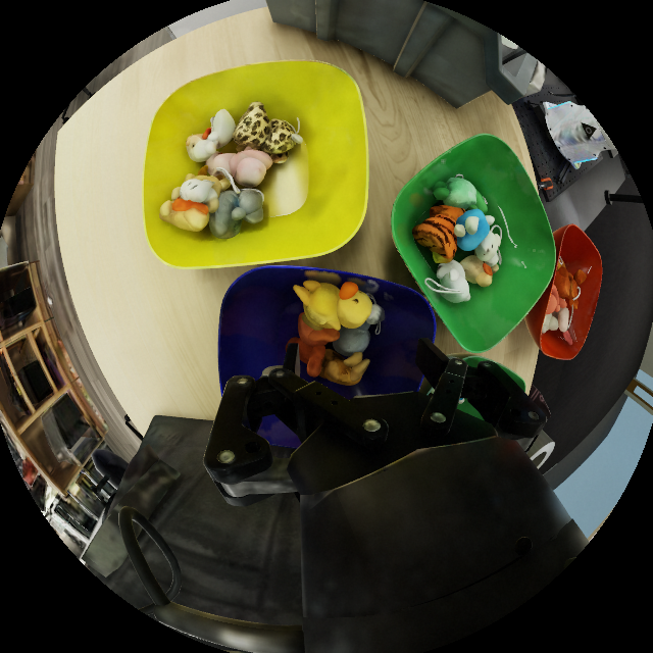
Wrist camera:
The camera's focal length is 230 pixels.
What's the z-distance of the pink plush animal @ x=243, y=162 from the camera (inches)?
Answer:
I'd say 6.8 inches.
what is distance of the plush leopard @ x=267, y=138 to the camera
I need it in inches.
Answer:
Its depth is about 6.8 inches.
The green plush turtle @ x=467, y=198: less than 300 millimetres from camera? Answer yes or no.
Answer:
yes
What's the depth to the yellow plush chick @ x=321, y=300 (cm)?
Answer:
The yellow plush chick @ x=321, y=300 sits about 21.1 centimetres away.
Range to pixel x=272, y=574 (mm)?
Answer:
Approximately 85 millimetres.
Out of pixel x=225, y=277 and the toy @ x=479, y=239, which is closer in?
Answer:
The toy @ x=479, y=239 is closest.
